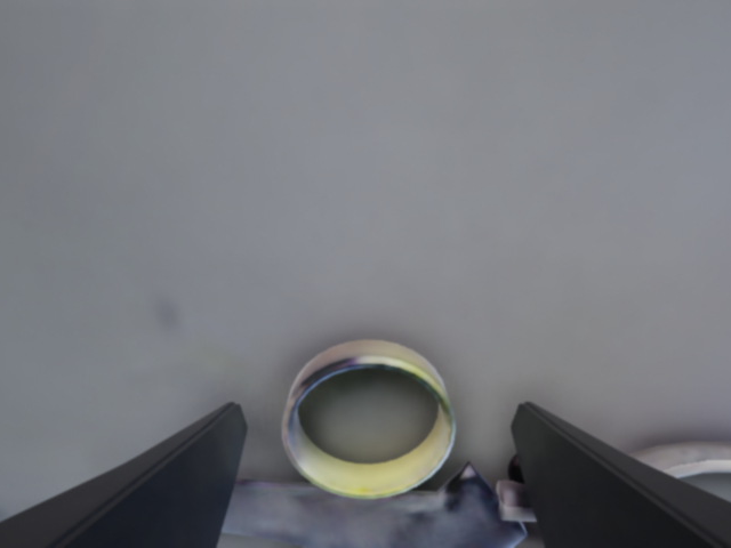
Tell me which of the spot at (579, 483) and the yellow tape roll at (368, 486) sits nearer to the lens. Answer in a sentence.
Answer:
Between the spot at (579, 483) and the yellow tape roll at (368, 486), the lens is nearest to the spot at (579, 483).
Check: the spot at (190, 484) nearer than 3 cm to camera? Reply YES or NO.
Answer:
NO
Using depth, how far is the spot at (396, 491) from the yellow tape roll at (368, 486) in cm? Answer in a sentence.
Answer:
The vector from the spot at (396, 491) to the yellow tape roll at (368, 486) has a length of 0.8 cm.
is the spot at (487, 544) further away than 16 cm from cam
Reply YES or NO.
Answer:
NO
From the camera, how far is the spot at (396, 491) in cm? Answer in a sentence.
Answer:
In this image, the depth of the spot at (396, 491) is roughly 11.5 cm.
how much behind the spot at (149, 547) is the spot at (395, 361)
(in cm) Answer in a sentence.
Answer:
Relative to the camera, the spot at (395, 361) is deeper than the spot at (149, 547) by 3.5 cm.
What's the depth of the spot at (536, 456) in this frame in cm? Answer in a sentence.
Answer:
Seen from the camera, the spot at (536, 456) lies at a depth of 9.5 cm.
